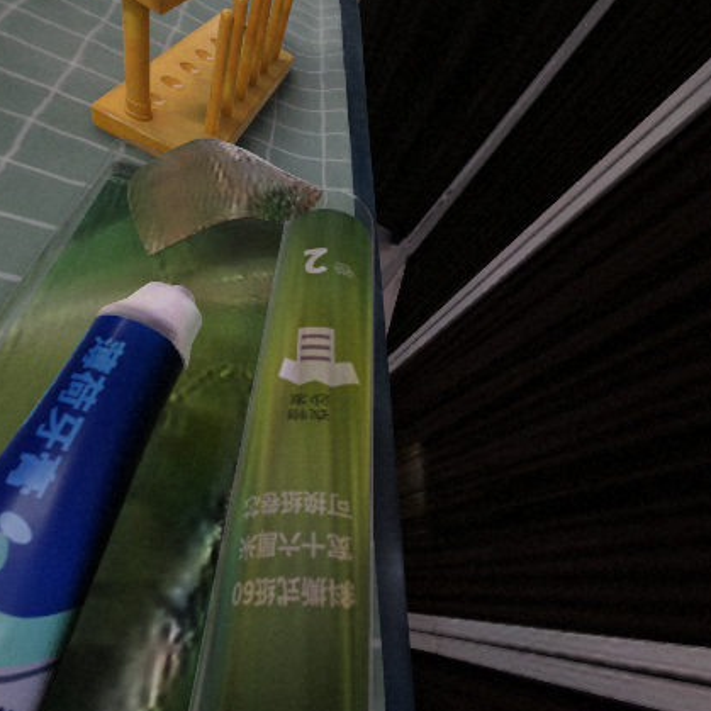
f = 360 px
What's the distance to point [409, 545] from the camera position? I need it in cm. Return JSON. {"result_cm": 61.1}
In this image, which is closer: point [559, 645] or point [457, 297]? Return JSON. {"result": "point [559, 645]"}
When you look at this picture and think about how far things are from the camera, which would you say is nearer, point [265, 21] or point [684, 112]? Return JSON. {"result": "point [265, 21]"}
